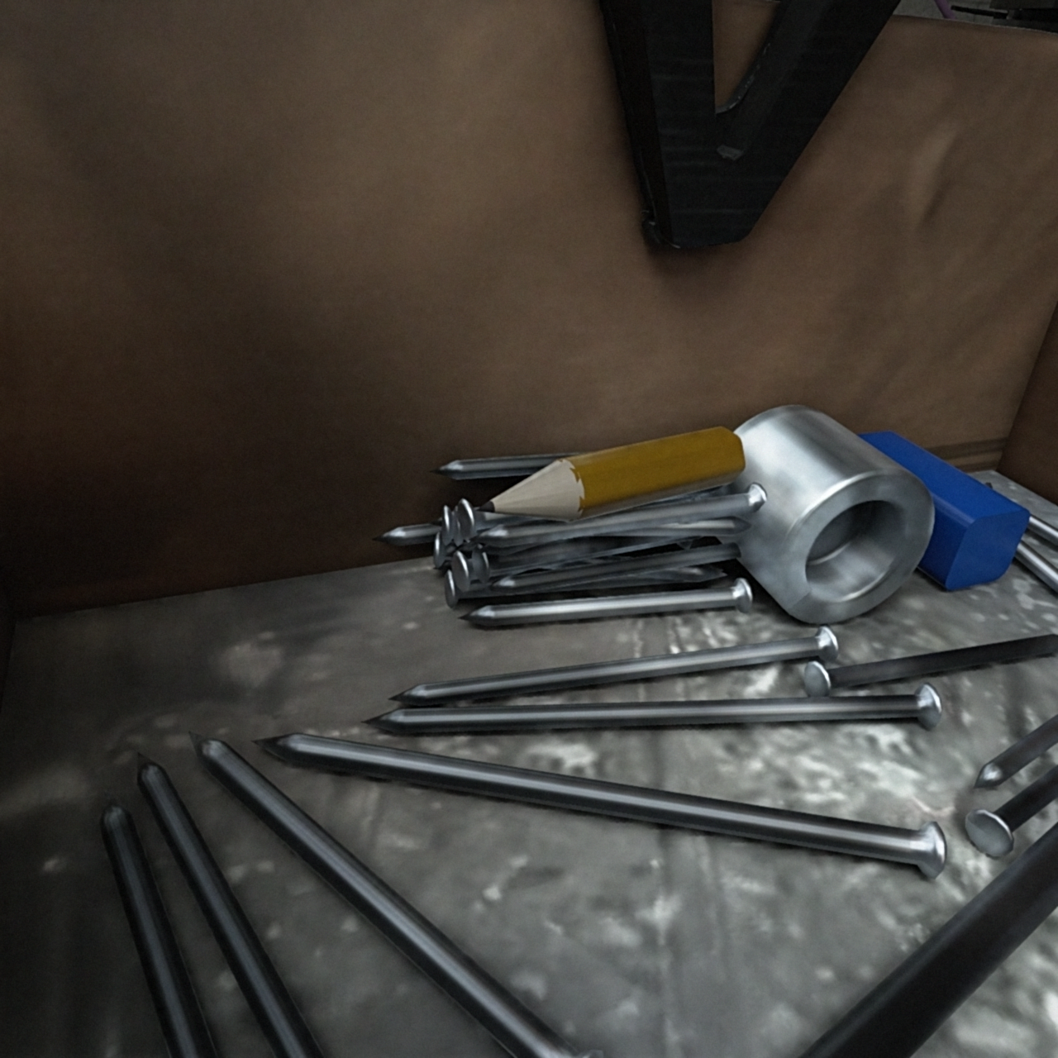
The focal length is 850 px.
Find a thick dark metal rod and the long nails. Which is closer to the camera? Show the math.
Thick dark metal rod: pixel (886, 1012), depth: about 6.1 cm
Long nails: pixel (570, 554), depth: about 10.1 cm
Depths: 6.1 < 10.1
Closer to the camera: thick dark metal rod
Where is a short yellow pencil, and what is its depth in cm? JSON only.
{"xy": [547, 490], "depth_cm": 9.1}
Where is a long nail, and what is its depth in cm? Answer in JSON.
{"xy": [974, 655], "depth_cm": 10.3}
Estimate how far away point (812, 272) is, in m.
0.118
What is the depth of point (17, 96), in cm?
7.4
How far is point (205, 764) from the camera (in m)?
0.079
